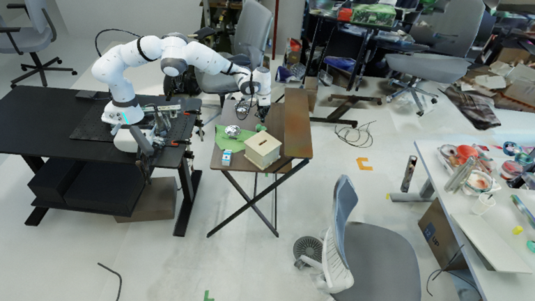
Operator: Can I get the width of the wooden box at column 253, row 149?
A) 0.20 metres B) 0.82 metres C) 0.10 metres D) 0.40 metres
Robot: A) 0.20 metres
